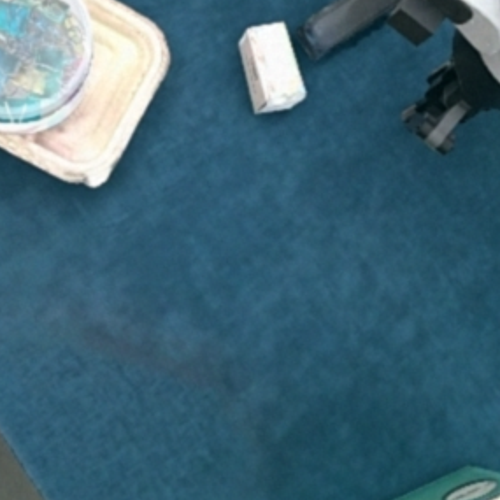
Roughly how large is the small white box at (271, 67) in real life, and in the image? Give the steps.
Actual span: about 6.3 cm
Endpoints: (261, 26), (282, 108)
Apparent span = sqrt((282 - 261)^2 + (108 - 26)^2) = 85 px
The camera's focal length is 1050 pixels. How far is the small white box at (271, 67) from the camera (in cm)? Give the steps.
Depth = focal length * actual span / apparent span = 1050 * 6.3 / 85 = 77.8 cm
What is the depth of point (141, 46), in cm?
73.5
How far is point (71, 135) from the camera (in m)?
0.71
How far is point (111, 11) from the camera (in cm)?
73.3
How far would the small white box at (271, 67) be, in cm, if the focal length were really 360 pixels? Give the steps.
Depth = focal length * actual span / apparent span = 360 * 6.3 / 85 = 26.7 cm
